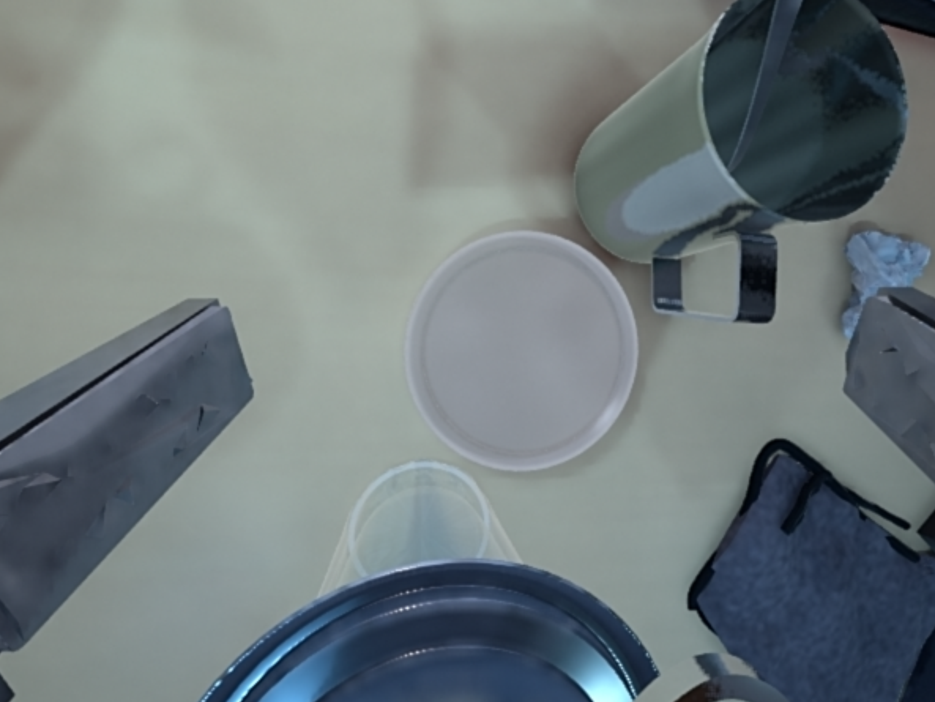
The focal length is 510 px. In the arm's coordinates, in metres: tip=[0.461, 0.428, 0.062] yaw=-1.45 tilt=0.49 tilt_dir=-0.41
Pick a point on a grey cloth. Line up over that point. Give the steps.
Grey cloth: pixel (817, 598)
Spot straight below the gripper: (455, 326)
Gap right in the picture ≈ 0.176 m
Gap up in the picture ≈ -0.136 m
Picture right, in the arm's axes = (cos(yaw), sin(yaw)) = (cos(-1.45), sin(-1.45)) = (0.121, -0.993)
Picture up, in the arm's axes = (-sin(yaw), cos(yaw)) = (0.993, 0.121)
Move = gap right · picture right + gap up · picture up = 0.176 · (0.121, -0.993) + (-0.136) · (0.993, 0.121) = (-0.114, -0.191) m
Target = tip + move = (0.461, 0.428) + (-0.114, -0.191) = (0.347, 0.237) m
Distance to move = √((-0.114)² + (-0.191)²) = 0.222 m
Lined up before moving (within 0.02 m)? 0.222 ≥ 0.02, so no
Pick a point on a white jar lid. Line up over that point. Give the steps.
White jar lid: pixel (506, 317)
Spot straight below the gripper: (455, 326)
Gap right in the picture ≈ 0.021 m
Gap up in the picture ≈ 0.004 m
Picture right, in the arm's axes = (cos(yaw), sin(yaw)) = (cos(-1.45), sin(-1.45)) = (0.121, -0.993)
Picture up, in the arm's axes = (-sin(yaw), cos(yaw)) = (0.993, 0.121)
Move = gap right · picture right + gap up · picture up = 0.021 · (0.121, -0.993) + 0.004 · (0.993, 0.121) = (0.007, -0.020) m
Target = tip + move = (0.461, 0.428) + (0.007, -0.020) = (0.468, 0.408) m
Distance to move = √(0.007² + (-0.020)²) = 0.021 m
Lined up before moving (within 0.02 m)? 0.021 ≥ 0.02, so no
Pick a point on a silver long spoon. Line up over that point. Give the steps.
Silver long spoon: pixel (782, 21)
Spot straight below the gripper: (455, 326)
Gap right in the picture ≈ 0.077 m
Gap up in the picture ≈ 0.080 m
Picture right, in the arm's axes = (cos(yaw), sin(yaw)) = (cos(-1.45), sin(-1.45)) = (0.121, -0.993)
Picture up, in the arm's axes = (-sin(yaw), cos(yaw)) = (0.993, 0.121)
Move = gap right · picture right + gap up · picture up = 0.077 · (0.121, -0.993) + 0.080 · (0.993, 0.121) = (0.089, -0.067) m
Target = tip + move = (0.461, 0.428) + (0.089, -0.067) = (0.550, 0.361) m
Distance to move = √(0.089² + (-0.067)²) = 0.111 m
Lined up before moving (within 0.02 m)? 0.111 ≥ 0.02, so no
